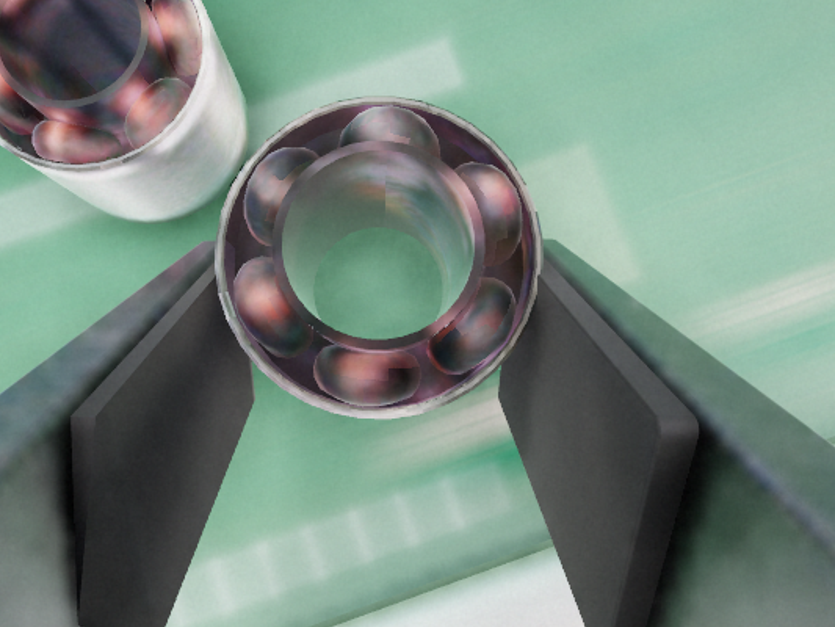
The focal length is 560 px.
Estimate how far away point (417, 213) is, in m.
0.09
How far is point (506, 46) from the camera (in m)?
0.13
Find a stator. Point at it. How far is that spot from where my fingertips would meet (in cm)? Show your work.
Where the fingertips would meet: pixel (377, 326), depth ≈ 9.6 cm
Stator: pixel (265, 212), depth ≈ 7.7 cm
Forward = object depth − fingertip depth = 7.7 − 9.6 = -1.9 cm
Right of the fingertips ≈ -1.6 cm
Down from the fingertips ≈ -1.5 cm
Straight-line distance = √(forward² + right² + down²) = √((-1.9)² + (-1.6)² + (-1.5)²) = 2.9 cm
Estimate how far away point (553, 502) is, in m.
0.07
